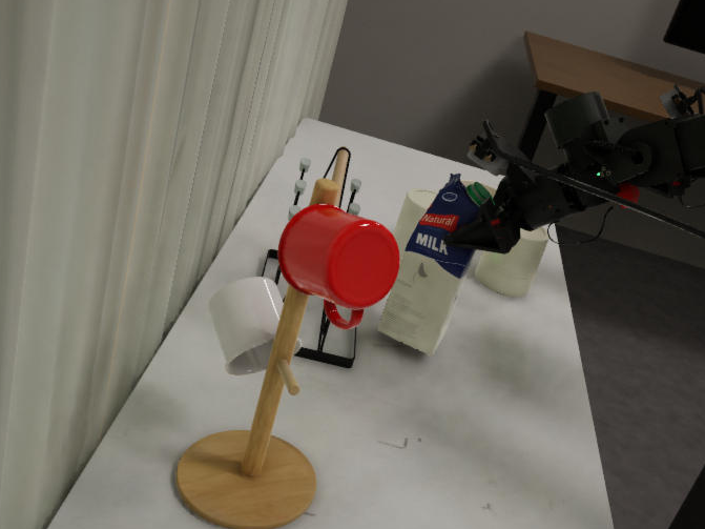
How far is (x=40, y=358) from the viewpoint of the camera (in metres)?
0.61

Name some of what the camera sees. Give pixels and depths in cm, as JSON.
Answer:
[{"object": "red mug", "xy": [354, 267], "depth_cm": 64.3}, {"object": "black wire cup rack", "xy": [339, 361], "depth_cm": 104.3}, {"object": "wooden mug tree", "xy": [273, 479], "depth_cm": 83.7}]

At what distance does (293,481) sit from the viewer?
2.762ft

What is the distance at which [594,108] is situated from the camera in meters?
0.94

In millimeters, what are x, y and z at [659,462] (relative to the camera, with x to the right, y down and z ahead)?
(825, 531, 2393)

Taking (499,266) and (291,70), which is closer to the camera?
(499,266)

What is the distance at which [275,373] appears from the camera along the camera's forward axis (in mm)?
773

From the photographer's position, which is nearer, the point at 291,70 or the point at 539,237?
the point at 539,237

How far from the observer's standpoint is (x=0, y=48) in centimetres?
39.9

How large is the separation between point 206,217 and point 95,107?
52.7 cm

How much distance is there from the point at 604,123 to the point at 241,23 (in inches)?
15.70

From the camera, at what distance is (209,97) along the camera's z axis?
2.930ft

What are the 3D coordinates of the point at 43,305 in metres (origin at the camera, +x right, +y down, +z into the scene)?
(-0.203, 0.027, 0.582)

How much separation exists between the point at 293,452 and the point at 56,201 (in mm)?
418

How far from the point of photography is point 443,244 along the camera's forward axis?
103.2 cm

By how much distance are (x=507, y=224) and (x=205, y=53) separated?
35.8 centimetres

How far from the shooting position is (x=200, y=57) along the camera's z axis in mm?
796

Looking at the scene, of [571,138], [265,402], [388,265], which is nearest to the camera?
[388,265]
